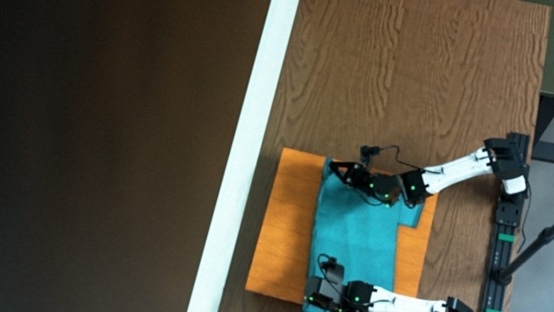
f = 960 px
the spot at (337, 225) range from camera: 2.73 metres
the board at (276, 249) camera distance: 2.72 metres
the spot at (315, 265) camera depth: 2.61 metres
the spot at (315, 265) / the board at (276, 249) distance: 0.15 metres
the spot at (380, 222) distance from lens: 2.73 metres
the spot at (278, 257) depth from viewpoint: 2.71 metres
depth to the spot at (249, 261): 2.80 metres
